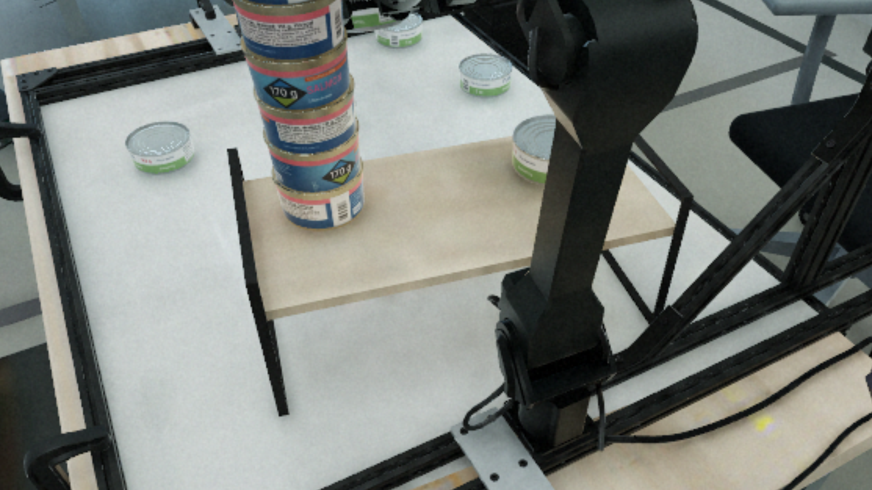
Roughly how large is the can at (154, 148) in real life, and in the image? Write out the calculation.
True span ≈ 8.2 cm
Edge pixels: (130, 155), (190, 140)
Apparent span = √((190 - 130)² + (155 - 140)²) = 62 px
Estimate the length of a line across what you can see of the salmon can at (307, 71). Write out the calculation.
True span ≈ 7.9 cm
Edge pixels: (250, 76), (348, 68)
Apparent span = √((348 - 250)² + (76 - 68)²) = 98 px
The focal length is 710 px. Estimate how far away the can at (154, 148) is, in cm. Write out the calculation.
Depth = focal length · true span / apparent span = 710 · 8.2 / 62 = 93.9 cm
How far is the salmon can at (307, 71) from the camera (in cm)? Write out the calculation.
Depth = focal length · true span / apparent span = 710 · 7.9 / 98 = 57.2 cm
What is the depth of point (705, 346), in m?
0.761
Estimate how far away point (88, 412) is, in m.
0.673
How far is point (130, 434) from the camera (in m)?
0.679
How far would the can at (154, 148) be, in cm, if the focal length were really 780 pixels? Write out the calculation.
Depth = focal length · true span / apparent span = 780 · 8.2 / 62 = 103.2 cm
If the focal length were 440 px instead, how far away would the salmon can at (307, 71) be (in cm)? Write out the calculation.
Depth = focal length · true span / apparent span = 440 · 7.9 / 98 = 35.5 cm
